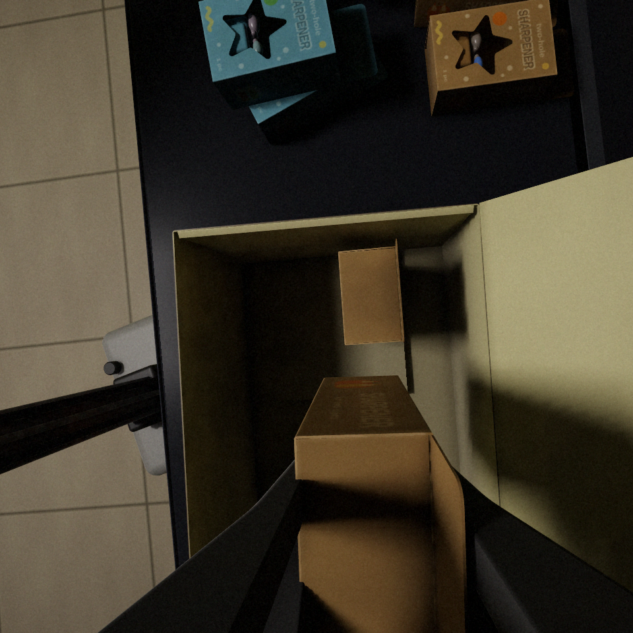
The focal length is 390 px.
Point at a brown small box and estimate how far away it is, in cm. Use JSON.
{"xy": [360, 464], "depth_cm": 8.9}
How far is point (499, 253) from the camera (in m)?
0.177
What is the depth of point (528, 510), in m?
0.172
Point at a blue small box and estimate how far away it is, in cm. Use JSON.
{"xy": [287, 55], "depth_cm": 23.1}
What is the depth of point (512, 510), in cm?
17.7
